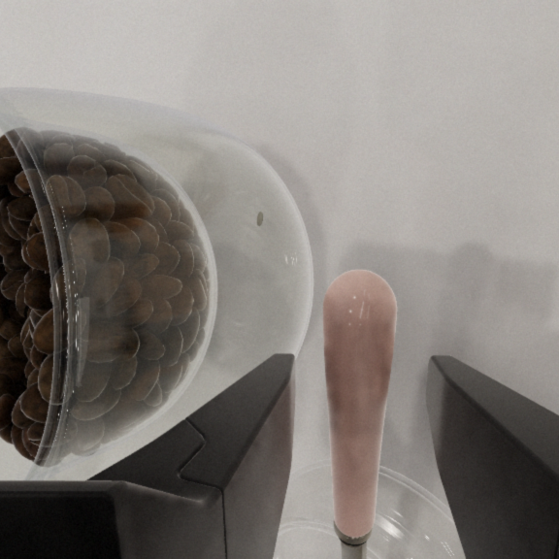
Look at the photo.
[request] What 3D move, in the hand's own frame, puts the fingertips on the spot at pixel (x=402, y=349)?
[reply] right: 1.3 cm; down: 1.1 cm; forward: 3.5 cm
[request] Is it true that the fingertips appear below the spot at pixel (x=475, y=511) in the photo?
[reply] no
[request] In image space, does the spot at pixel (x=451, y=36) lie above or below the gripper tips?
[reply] above
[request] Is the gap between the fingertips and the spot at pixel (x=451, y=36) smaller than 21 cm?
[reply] yes
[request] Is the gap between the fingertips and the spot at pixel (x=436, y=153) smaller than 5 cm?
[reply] no
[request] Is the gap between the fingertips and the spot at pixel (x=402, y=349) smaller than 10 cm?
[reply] yes
